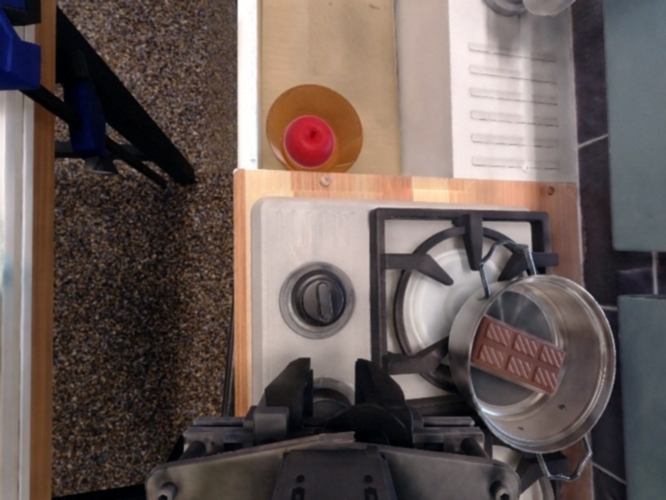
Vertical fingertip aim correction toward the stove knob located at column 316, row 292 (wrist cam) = Up
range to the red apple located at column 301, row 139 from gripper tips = 19.5 centimeters
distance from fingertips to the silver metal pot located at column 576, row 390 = 16.0 centimeters
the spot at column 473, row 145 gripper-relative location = Right: 10.9 centimeters, up: 14.6 centimeters, forward: 9.0 centimeters
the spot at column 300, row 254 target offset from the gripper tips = Left: 2.1 centimeters, up: 6.1 centimeters, forward: 4.8 centimeters
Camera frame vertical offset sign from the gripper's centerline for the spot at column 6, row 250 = Up
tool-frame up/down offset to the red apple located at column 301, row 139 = Up: 15.8 centimeters
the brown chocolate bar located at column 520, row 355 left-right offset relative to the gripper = Right: 11.5 centimeters
